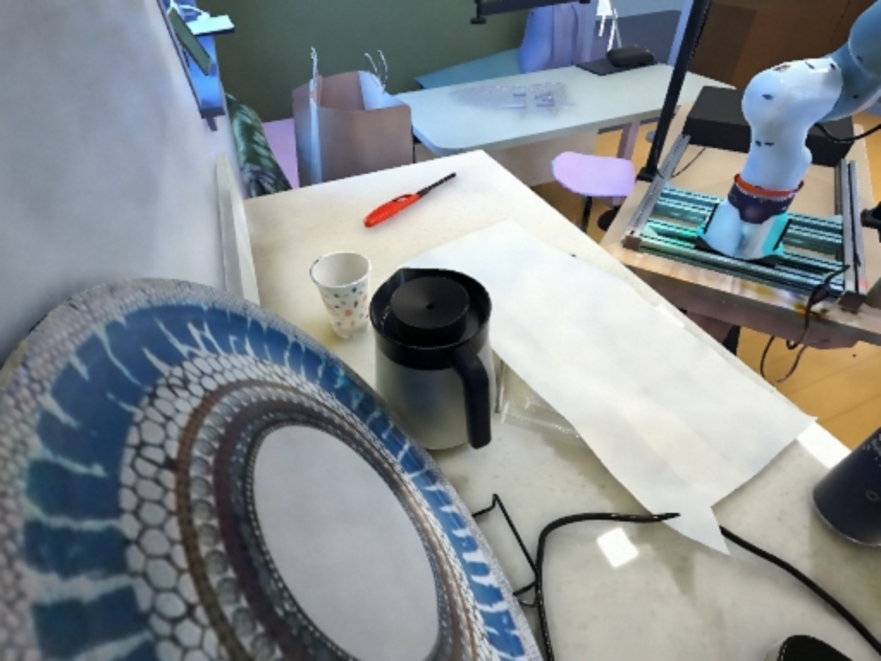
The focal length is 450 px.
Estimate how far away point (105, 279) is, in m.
0.27
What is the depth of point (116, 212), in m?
0.33
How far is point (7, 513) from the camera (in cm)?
13.4
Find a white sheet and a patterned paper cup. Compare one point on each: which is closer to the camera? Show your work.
White sheet: at (651, 384), depth ≈ 59.9 cm
Patterned paper cup: at (331, 276), depth ≈ 68.6 cm
Compare the depths: 59.9 < 68.6
Answer: white sheet
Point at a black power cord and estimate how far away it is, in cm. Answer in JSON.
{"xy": [542, 618], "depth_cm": 40.9}
